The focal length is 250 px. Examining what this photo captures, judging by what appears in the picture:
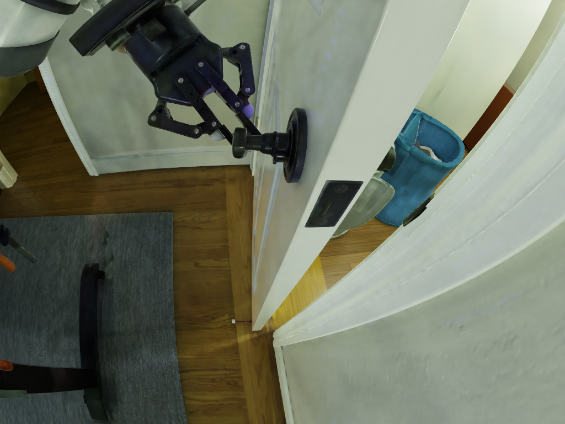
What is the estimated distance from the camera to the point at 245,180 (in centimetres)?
133.2

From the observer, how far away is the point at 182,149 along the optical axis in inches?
47.59

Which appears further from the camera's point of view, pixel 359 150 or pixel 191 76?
pixel 191 76

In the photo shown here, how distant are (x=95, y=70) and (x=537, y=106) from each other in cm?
122.1

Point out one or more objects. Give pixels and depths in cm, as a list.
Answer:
- door [324, 85]: 13.6 cm

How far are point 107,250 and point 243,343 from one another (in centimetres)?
76.3

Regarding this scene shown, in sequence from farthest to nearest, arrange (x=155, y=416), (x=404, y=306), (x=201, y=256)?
1. (x=201, y=256)
2. (x=155, y=416)
3. (x=404, y=306)

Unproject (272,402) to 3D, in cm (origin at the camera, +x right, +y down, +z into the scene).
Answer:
(-3.8, 74.0, 78.1)

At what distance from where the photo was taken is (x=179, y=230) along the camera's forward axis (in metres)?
1.113

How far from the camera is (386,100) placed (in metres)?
0.099

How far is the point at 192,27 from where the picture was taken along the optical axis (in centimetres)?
18.8

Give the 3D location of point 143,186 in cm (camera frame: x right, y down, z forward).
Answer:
(-75.2, -13.6, 120.5)

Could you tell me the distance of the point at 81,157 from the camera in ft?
3.447

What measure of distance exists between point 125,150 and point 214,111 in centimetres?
54.0

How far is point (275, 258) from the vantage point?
0.308 m

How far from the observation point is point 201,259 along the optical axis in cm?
105.9

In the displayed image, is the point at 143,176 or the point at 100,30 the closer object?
the point at 100,30

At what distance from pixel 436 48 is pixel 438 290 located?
0.145 metres
